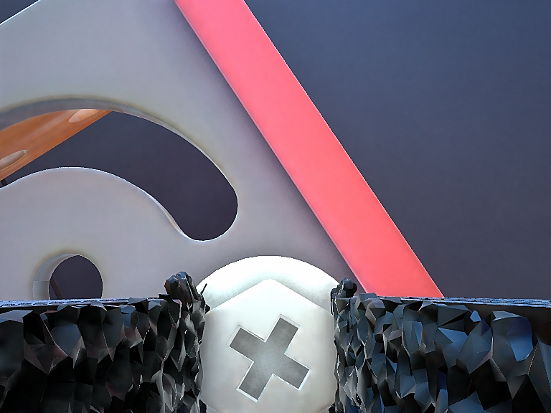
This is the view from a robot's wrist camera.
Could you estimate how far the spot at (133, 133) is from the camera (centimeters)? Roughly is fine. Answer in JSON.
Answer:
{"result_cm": 29}
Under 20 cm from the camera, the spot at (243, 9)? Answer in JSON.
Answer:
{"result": true}
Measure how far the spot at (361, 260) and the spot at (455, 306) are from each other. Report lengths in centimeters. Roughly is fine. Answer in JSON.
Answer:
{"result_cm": 8}
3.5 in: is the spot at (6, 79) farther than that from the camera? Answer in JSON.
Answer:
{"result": true}
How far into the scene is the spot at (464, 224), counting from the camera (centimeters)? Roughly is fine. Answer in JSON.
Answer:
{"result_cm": 28}
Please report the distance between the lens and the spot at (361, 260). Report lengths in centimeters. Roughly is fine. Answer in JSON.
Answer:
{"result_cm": 12}
